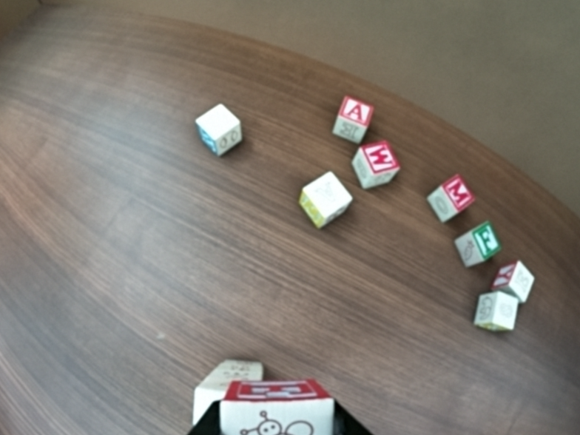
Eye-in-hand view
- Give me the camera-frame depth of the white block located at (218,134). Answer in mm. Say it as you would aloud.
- two hundred fifty-seven millimetres
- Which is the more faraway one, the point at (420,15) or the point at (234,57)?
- the point at (234,57)
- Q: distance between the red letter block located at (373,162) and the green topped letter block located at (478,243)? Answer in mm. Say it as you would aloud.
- one hundred twenty-seven millimetres
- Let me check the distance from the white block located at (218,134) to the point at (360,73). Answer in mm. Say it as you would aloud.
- one hundred ninety-seven millimetres
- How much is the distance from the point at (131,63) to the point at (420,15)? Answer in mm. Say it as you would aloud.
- three hundred fifty-six millimetres
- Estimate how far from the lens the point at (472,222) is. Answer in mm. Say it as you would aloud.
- two hundred eighty-six millimetres
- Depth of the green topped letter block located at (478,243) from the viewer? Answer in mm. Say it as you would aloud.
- two hundred forty-five millimetres
